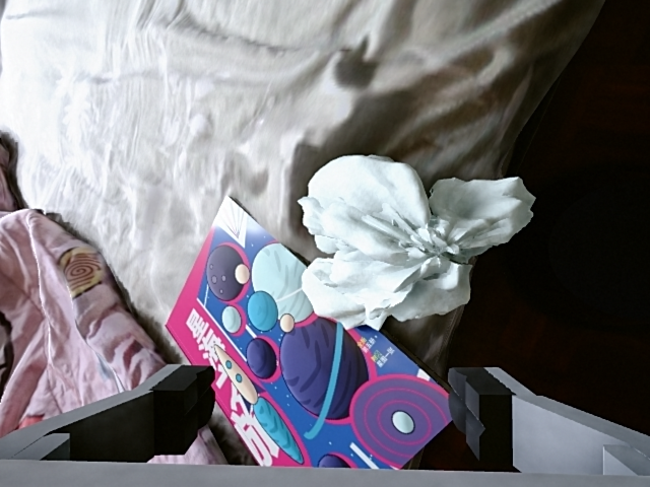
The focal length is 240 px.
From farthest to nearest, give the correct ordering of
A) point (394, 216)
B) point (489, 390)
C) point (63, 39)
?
point (63, 39)
point (394, 216)
point (489, 390)

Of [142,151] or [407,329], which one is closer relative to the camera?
[407,329]

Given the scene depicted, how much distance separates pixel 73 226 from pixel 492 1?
52.1 cm

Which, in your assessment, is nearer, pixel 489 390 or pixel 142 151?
pixel 489 390

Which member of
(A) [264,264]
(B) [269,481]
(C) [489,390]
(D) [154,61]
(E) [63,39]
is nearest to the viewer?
(B) [269,481]

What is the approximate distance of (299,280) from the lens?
170 millimetres

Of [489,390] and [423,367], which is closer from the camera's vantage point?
[489,390]

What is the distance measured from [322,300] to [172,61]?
0.277 metres

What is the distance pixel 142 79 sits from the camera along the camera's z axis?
0.281m

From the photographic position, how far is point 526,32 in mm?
132

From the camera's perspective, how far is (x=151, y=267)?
10.83 inches

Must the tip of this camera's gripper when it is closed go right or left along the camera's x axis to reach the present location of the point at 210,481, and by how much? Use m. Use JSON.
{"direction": "left", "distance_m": 0.016}

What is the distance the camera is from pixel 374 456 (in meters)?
0.146

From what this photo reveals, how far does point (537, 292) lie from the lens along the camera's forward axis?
40.9 centimetres

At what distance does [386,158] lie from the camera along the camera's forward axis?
0.133 meters

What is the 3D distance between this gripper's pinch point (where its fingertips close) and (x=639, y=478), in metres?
0.068

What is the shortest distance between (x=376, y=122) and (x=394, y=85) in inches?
0.97

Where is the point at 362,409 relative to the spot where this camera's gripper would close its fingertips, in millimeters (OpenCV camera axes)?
(21, 53, 65)

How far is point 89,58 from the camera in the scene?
0.367 meters

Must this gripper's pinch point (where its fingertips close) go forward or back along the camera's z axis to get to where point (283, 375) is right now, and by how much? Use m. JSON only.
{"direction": "forward", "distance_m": 0.092}

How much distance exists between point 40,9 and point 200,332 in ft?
2.119

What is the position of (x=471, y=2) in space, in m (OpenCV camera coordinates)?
(0.081, -0.134, 0.136)

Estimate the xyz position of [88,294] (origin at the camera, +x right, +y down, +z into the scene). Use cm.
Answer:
(-27.3, 5.9, 28.3)

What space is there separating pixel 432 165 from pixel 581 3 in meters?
0.123

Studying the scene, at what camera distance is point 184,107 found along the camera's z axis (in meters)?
0.243

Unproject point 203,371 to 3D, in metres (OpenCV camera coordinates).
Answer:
(-0.038, 0.040, 0.077)

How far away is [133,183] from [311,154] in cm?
26.3
